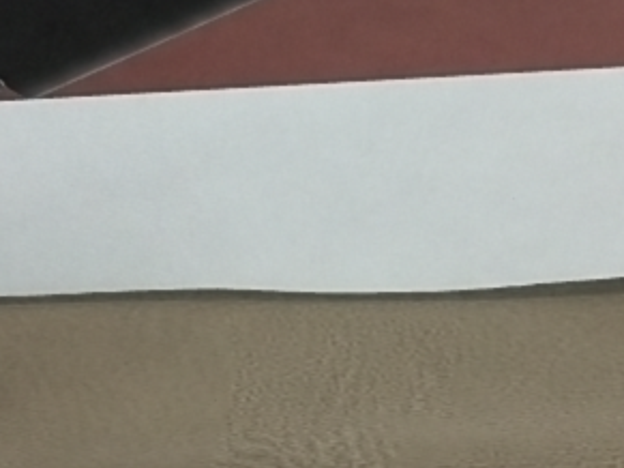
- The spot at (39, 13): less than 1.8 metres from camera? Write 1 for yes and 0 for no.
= 1
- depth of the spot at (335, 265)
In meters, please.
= 2.26
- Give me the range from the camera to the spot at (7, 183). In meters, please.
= 2.31
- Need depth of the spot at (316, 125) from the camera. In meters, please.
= 2.37
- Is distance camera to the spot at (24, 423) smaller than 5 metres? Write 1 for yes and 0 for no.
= 1
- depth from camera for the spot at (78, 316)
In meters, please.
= 2.19
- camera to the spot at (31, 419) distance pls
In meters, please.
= 2.12
